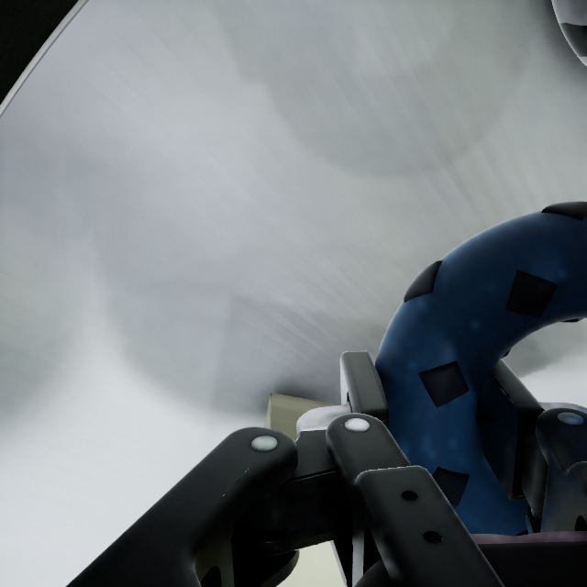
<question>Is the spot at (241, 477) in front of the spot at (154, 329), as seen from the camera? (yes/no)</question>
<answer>yes</answer>
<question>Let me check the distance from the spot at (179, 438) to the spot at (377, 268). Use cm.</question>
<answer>11.7 cm</answer>
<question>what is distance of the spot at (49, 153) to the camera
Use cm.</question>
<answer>24.7 cm</answer>
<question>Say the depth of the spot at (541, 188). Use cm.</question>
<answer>25.6 cm</answer>
